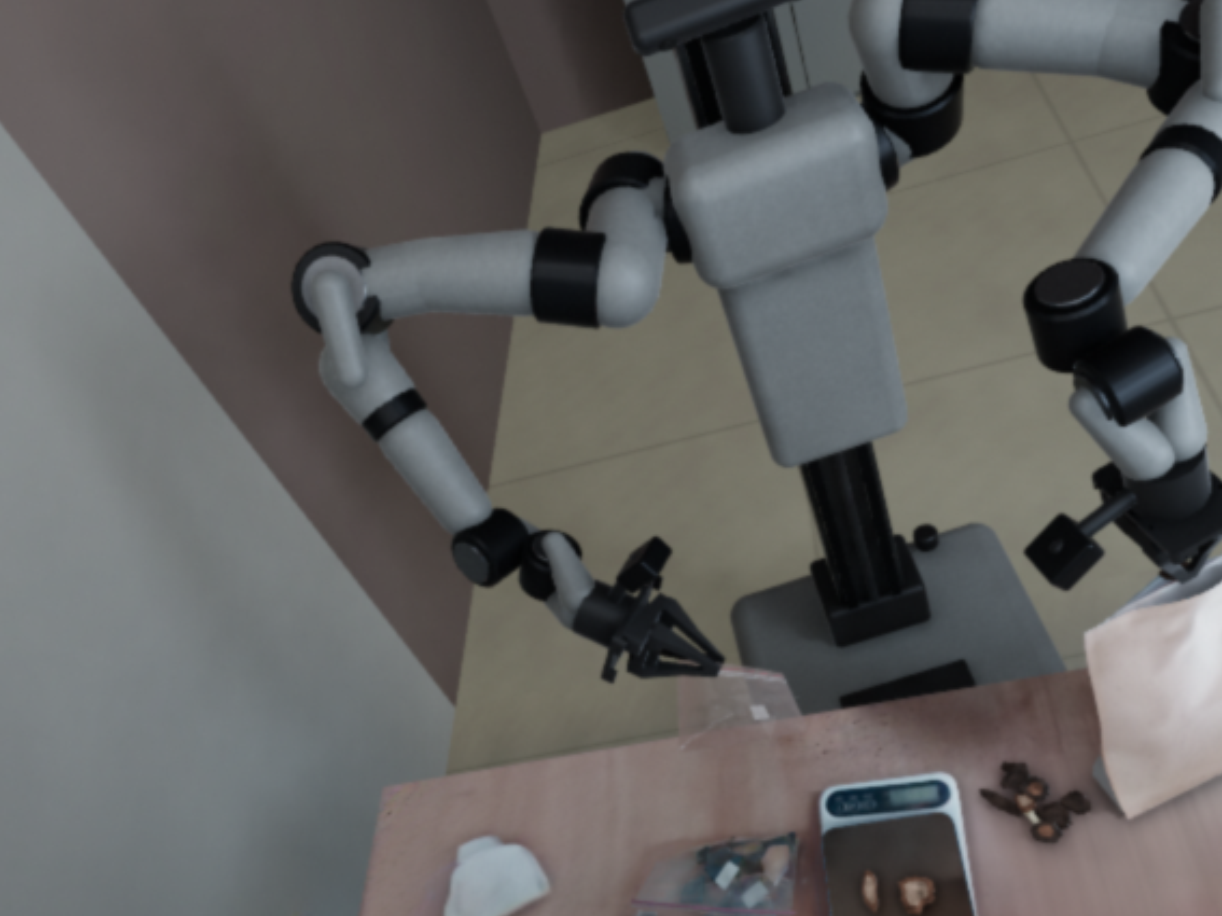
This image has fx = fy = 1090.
[request] how wide is the clear zip bag at (764,705), more than 0.2 metres?
[reply] no
[request] What's the distance to the digital kitchen scale at (927,820) from the camera position? Round it.
[reply] It's roughly 1.03 metres from the lens.
[request] What is the distance between the camera and the clear zip bag at (764,705)? Round it.
[reply] The camera is 1.09 metres from the clear zip bag at (764,705).
